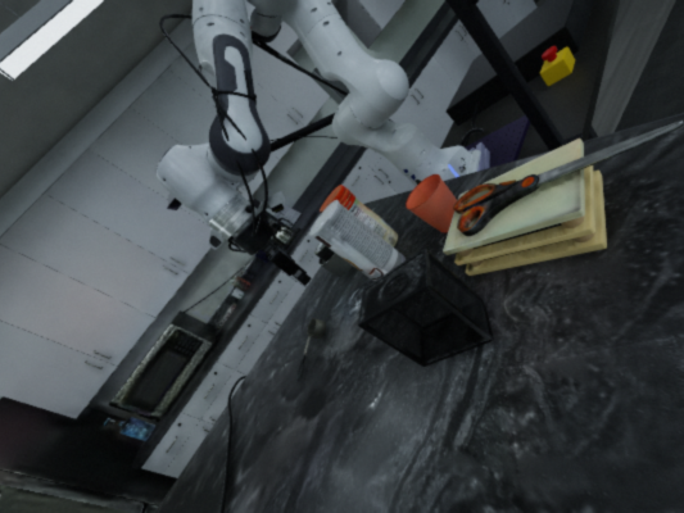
Operator: Compute the depth of the drawer at (273,294) in camera coordinates. Give it in cm. Round it.
Robot: 234
Operator: What's the straight distance from the pale yellow block at (553,198) over to pixel (539,405) (cm)? Round it.
Robot: 19
Operator: Distance of the pale yellow block at (553,198) from the lens (cm)? Round it.
Robot: 26
